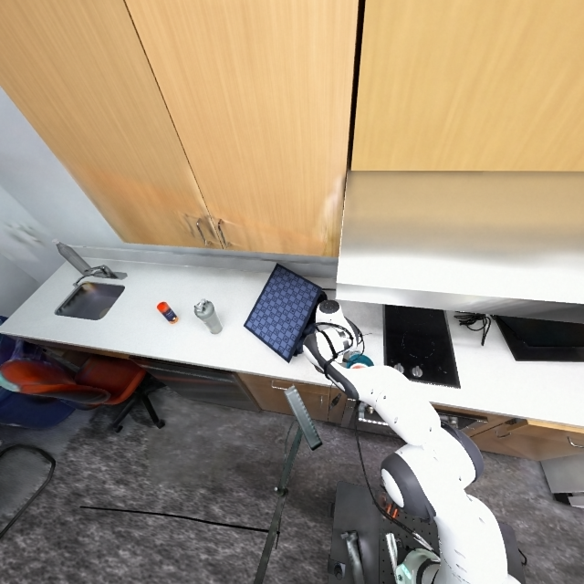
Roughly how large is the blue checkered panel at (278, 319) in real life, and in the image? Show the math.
Real size ≈ 40.2 cm
Edge pixels: (265, 344), (302, 276)
Size in the image = sqrt((302 - 265)^2 + (344 - 276)^2) = 77 px
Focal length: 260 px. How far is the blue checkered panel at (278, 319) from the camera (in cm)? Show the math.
Distance = focal length * real size / size in the image = 260 * 40.2 / 77 = 135.7 cm
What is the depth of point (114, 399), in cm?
154.1
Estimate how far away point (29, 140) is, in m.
1.180
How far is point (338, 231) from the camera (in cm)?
81.5
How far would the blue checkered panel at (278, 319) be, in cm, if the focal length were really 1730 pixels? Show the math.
Distance = focal length * real size / size in the image = 1730 * 40.2 / 77 = 903.2 cm
